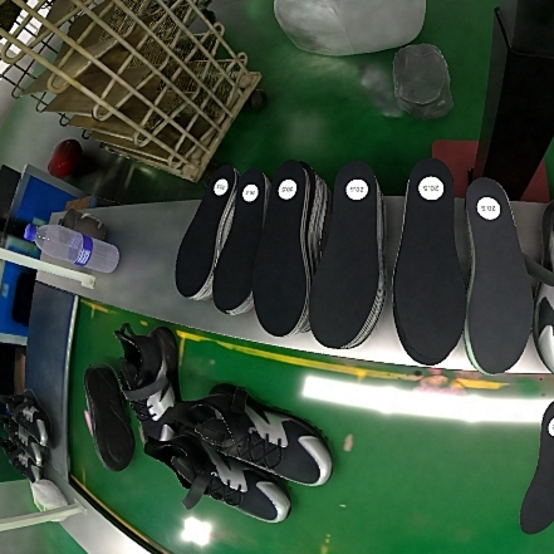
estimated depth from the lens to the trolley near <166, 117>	111.1 centimeters
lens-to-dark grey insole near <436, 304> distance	30.3 centimeters
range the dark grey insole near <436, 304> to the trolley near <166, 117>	119.8 centimeters
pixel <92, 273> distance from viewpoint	73.5 centimeters
